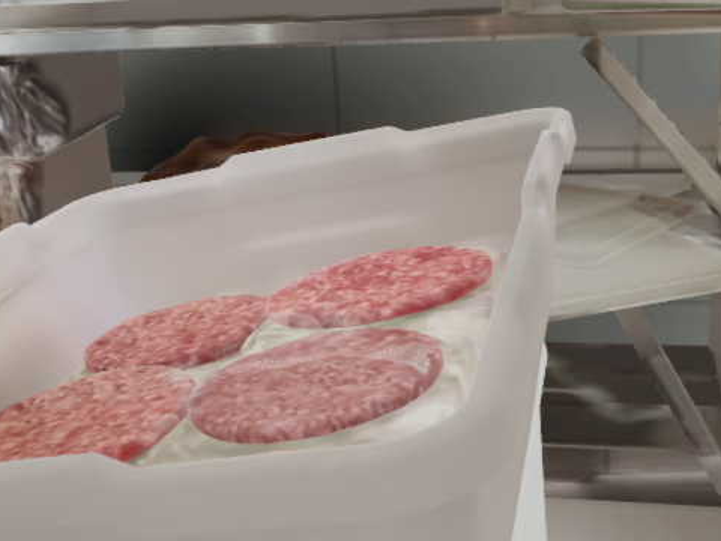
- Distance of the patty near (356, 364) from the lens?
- 0.645 metres
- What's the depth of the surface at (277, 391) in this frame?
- 0.633 metres
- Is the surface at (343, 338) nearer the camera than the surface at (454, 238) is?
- Yes
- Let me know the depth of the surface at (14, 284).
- 0.793 metres
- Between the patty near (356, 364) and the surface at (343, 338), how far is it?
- 0.047 metres
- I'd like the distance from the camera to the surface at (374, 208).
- 0.877 metres
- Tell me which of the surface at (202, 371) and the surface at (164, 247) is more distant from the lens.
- The surface at (164, 247)
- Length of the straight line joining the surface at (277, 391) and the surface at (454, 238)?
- 0.274 metres
